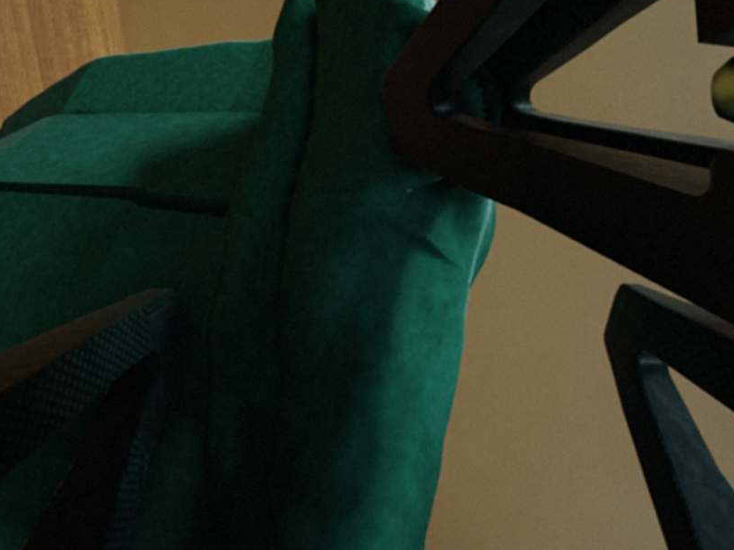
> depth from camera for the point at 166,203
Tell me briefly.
It's about 150 millimetres away.
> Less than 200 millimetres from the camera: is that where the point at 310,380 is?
yes
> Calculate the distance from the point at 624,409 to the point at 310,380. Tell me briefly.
It's about 62 millimetres.
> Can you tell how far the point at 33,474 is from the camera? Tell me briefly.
121 millimetres.
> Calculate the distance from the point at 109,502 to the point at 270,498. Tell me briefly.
It comes to 29 millimetres.
